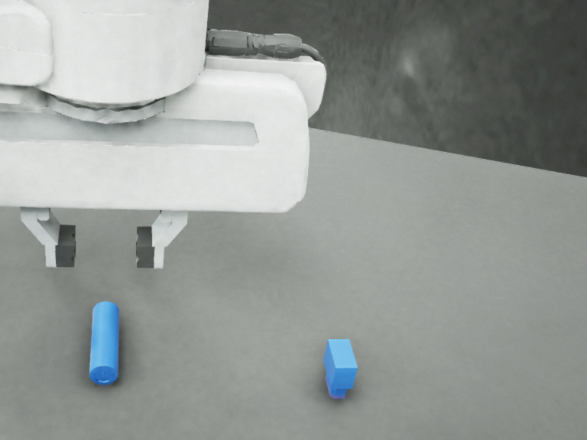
Input: Find the depth of the thin blue cylinder at x=105, y=373. Report lengths in centimeters.
Output: approximately 42.0 centimetres
Input: Not the pixel distance, the real one: how far is the thin blue cylinder at x=105, y=373 from the point at x=384, y=334? Report lengths in centimeters.
Output: approximately 17.1 centimetres
Input: What's the range from the camera to the point at x=179, y=37? Report lengths in centimeters.
Output: approximately 33.1 centimetres
